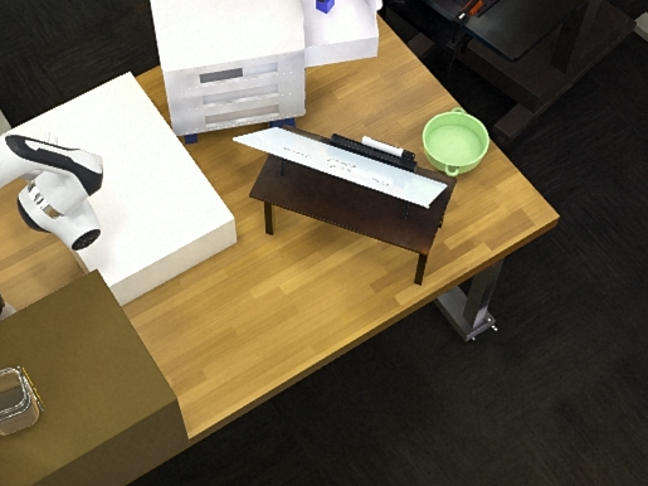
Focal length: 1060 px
What distance is the clear plastic jar located at (1, 402) from the camera at in metres?
1.97

Where along the depth axis is the light green bowl located at (463, 136), counting from the camera in metres?
2.57

Can you measure the clear plastic jar located at (1, 402) to the light green bowl located at (463, 136) in metres?
1.25

Need to know the nearer one: the whiteboard located at (296, 145) or point (443, 477).
whiteboard located at (296, 145)

Depth of point (288, 307) from the viewer in metres?
2.37

